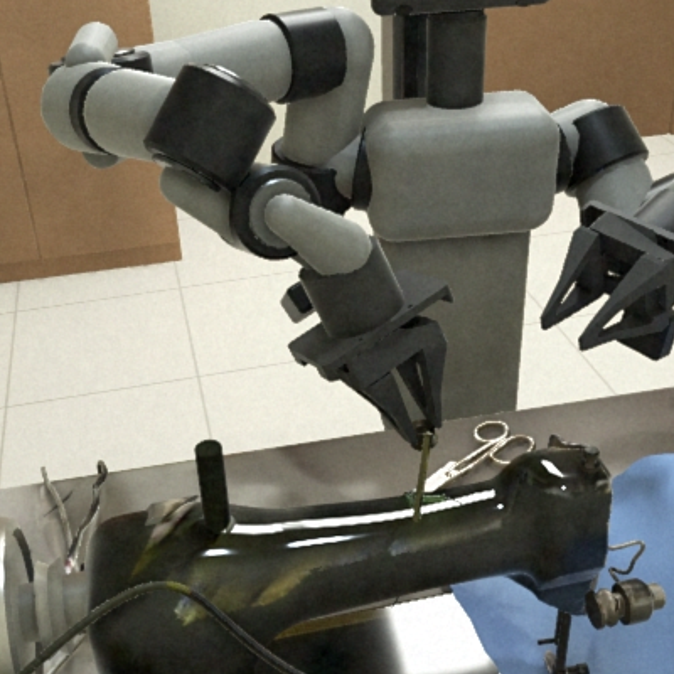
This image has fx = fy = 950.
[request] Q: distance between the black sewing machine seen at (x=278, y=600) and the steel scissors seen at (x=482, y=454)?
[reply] The segment joining the black sewing machine seen at (x=278, y=600) and the steel scissors seen at (x=482, y=454) has a length of 39.4 centimeters.
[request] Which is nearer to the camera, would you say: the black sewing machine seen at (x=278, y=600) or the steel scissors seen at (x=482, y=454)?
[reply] Of the two, the black sewing machine seen at (x=278, y=600) and the steel scissors seen at (x=482, y=454), the one nearest the camera is the black sewing machine.
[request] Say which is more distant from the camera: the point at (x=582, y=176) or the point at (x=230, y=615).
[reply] In terms of distance to the camera, between the point at (x=582, y=176) and the point at (x=230, y=615) the larger belongs to the point at (x=582, y=176).
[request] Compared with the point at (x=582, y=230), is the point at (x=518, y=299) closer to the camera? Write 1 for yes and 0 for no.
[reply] 0
